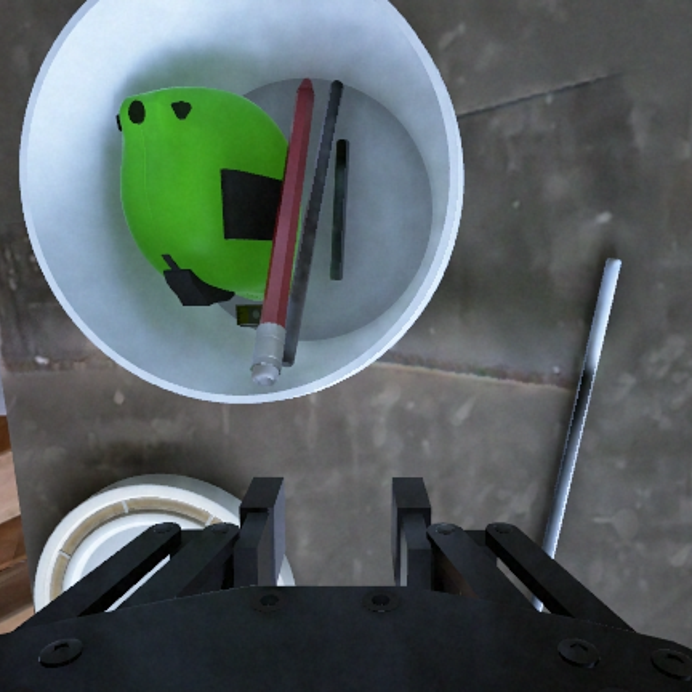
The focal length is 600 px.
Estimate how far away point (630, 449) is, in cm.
22.9
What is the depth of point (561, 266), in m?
0.223
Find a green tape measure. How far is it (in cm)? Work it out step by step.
Pixel: (172, 191)
Edges: (199, 86), (212, 304)
Size in the image = sqrt((212 - 199)^2 + (304 - 86)^2) = 218 px
Actual size ≈ 6.4 cm
Distance = focal length * actual size / size in the image = 600 * 6.4 / 218 = 17.6 cm
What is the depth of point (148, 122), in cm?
16.6
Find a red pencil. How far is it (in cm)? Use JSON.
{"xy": [274, 335], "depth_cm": 15.5}
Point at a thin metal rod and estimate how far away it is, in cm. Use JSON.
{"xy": [300, 289], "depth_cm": 18.1}
